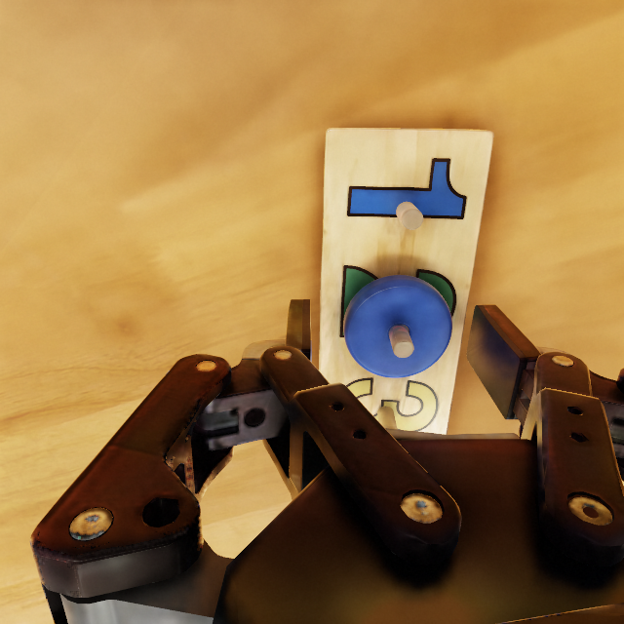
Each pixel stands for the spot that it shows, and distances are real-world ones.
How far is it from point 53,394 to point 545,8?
230 millimetres

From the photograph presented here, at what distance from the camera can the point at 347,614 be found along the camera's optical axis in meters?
0.062

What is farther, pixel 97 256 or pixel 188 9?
pixel 97 256

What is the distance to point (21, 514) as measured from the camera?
0.231 meters

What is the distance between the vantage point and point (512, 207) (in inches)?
6.77

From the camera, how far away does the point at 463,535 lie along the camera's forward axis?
7.4 centimetres

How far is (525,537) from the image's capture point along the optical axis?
0.245 feet

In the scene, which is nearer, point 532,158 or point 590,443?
point 590,443

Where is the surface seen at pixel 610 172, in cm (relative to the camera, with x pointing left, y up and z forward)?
(-10.5, 4.9, 16.7)

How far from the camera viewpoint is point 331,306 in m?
0.174

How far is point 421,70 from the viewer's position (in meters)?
0.154

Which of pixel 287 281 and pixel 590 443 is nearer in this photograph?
pixel 590 443

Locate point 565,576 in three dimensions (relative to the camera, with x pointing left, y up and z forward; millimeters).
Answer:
(-36, -38, 68)

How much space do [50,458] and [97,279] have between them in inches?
3.71

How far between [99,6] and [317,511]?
15.8 centimetres

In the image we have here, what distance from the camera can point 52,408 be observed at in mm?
206

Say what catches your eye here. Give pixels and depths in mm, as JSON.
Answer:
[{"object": "blue disk", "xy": [423, 299], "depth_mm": 162}]

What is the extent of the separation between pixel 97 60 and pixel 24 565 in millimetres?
243
